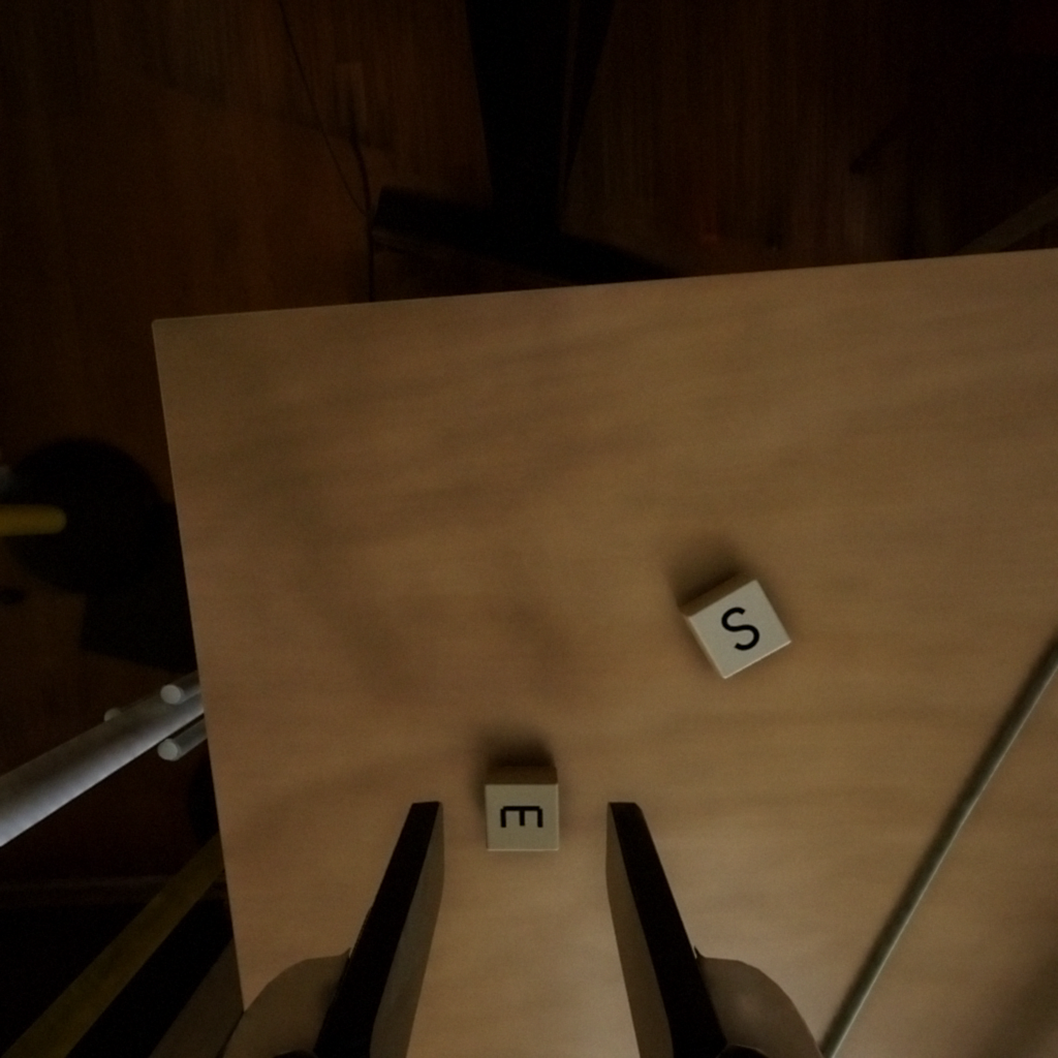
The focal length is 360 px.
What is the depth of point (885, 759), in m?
0.097
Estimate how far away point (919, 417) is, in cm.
9.0
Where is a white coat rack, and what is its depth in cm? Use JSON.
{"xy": [29, 791], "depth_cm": 23.1}
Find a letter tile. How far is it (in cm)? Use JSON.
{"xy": [520, 828], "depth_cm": 9.3}
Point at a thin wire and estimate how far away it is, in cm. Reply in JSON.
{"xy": [1024, 712], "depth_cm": 9.3}
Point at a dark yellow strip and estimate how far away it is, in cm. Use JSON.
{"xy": [170, 900], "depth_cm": 64.2}
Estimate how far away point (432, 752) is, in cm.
9.9
